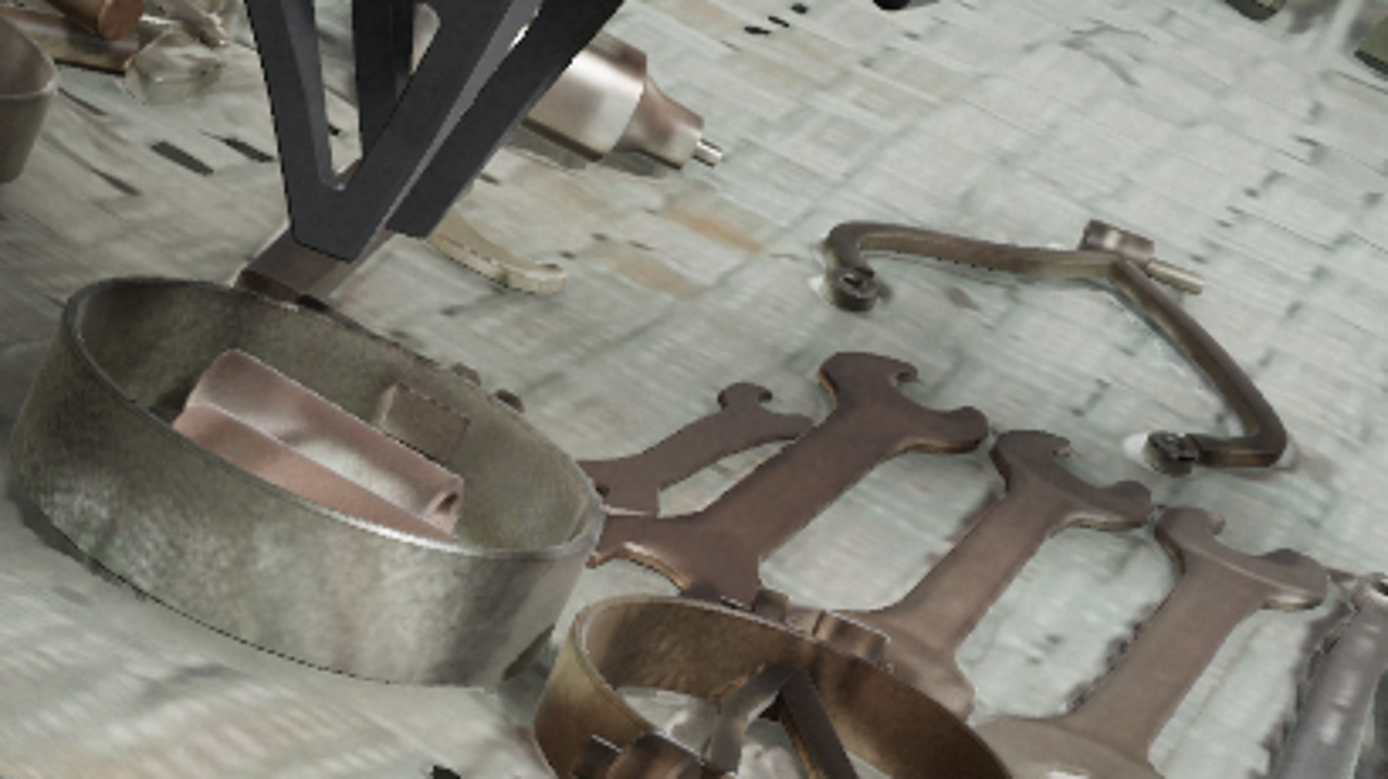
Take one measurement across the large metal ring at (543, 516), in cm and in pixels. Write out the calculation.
Real span ≈ 12.4 cm
Edge pixels: (41, 364), (568, 598)
Span in pixels = √((568 − 41)² + (598 − 364)²) = 577 px
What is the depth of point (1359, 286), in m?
1.066
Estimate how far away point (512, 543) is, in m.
0.627
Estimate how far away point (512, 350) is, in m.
0.767
